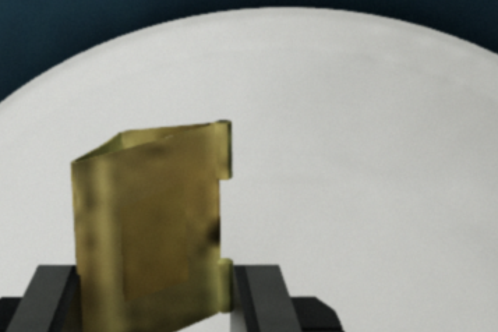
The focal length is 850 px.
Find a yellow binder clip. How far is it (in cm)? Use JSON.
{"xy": [145, 247], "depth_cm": 11.8}
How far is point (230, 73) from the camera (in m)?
0.184
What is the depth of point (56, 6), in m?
0.196
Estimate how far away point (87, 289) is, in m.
0.120
